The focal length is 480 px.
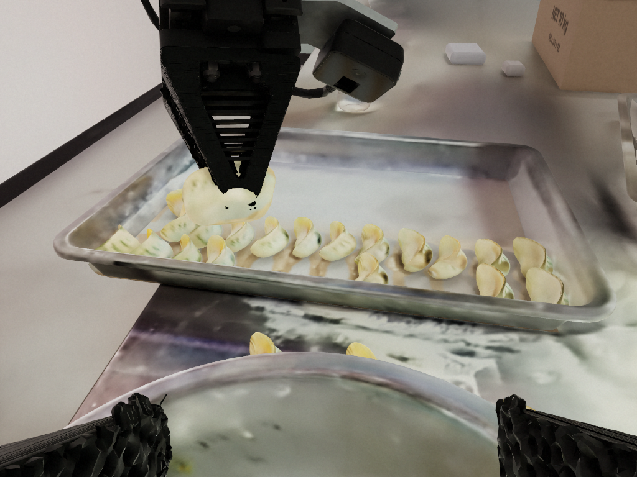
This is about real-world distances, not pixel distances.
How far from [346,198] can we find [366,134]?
0.119 meters

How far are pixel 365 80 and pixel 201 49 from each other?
0.092 metres

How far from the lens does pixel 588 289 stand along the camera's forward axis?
0.380 metres

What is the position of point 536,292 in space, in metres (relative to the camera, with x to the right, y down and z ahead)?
(0.191, 0.047, 0.418)

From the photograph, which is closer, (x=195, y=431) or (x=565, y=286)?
(x=195, y=431)

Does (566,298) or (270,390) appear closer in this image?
(270,390)

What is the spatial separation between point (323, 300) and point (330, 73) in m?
0.210

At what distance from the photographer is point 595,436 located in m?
0.064

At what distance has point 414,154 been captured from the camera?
0.653m

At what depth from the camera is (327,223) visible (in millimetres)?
545

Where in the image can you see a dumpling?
(204, 210)

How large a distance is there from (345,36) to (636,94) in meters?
0.812

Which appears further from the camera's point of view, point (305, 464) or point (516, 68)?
point (516, 68)

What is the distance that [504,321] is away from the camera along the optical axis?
15.55 inches

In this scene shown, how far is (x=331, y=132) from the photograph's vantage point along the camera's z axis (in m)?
0.671

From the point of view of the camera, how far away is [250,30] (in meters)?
0.226

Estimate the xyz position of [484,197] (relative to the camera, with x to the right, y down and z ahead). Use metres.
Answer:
(0.208, -0.052, 0.599)

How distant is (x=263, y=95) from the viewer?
0.252 metres
